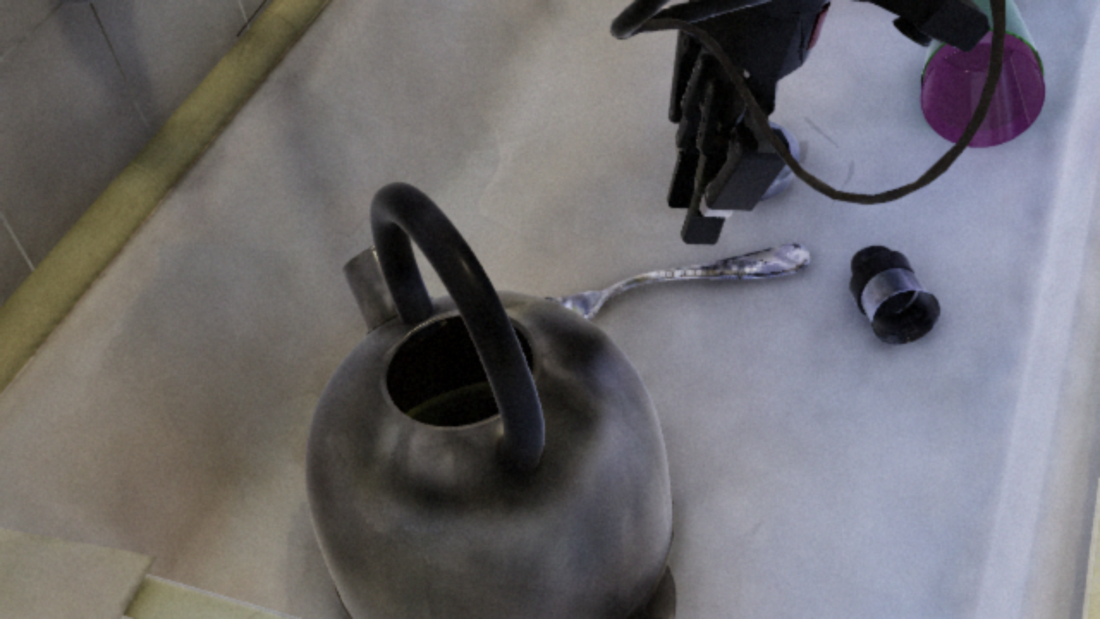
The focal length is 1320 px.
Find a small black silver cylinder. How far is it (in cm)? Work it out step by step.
Location: (872, 270)
Opposite edges: (857, 252), (921, 338)
Size in pixels = √((921 − 857)² + (338 − 252)²) = 107 px
Physical size ≈ 6.4 cm
Distance = focal length × physical size ÷ size in pixels = 1320 × 6.4 ÷ 107 = 79.0 cm
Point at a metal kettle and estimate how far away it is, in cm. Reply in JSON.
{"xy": [518, 470], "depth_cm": 59.6}
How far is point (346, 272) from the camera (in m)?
0.70
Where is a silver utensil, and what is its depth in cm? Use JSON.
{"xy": [788, 253], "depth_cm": 83.6}
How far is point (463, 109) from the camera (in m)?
0.95
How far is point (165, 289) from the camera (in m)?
0.71
